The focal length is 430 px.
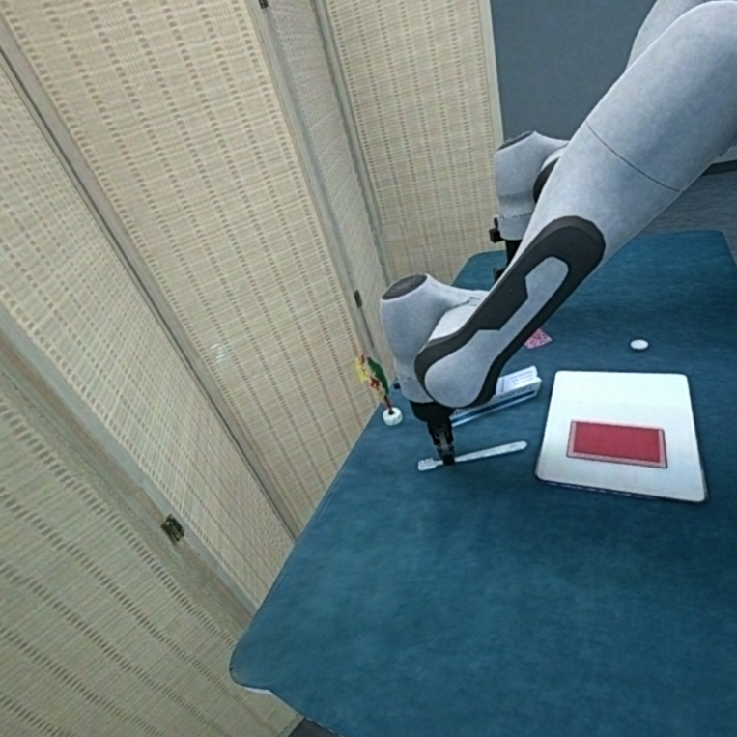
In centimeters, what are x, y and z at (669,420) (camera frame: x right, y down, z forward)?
(49.6, 8.6, 70.7)

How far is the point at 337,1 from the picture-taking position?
127.0 centimetres

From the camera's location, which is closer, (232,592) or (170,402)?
(232,592)

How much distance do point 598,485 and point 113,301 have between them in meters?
0.91

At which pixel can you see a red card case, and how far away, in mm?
(643, 443), 676 mm

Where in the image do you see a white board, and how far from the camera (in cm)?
(666, 408), 73.0 cm

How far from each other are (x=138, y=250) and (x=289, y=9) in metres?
0.71

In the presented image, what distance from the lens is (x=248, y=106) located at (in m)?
0.96

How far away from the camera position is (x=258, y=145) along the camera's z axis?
1.00m

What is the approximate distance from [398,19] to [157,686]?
173.2 cm

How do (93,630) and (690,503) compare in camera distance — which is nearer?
(690,503)

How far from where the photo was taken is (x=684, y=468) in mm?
630

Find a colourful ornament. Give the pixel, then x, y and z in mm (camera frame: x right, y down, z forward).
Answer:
(389, 417), at (44, 103, 893)

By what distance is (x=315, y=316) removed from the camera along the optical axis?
1.23 metres

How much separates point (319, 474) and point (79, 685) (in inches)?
32.96

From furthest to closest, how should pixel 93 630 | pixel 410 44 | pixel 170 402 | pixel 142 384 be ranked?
1. pixel 410 44
2. pixel 170 402
3. pixel 142 384
4. pixel 93 630

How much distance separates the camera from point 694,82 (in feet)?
1.04

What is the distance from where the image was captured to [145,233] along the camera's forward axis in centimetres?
96.4

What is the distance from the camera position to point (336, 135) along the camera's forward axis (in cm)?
131.7

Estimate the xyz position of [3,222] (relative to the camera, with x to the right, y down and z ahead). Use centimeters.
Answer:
(-50.1, -20.0, 58.9)
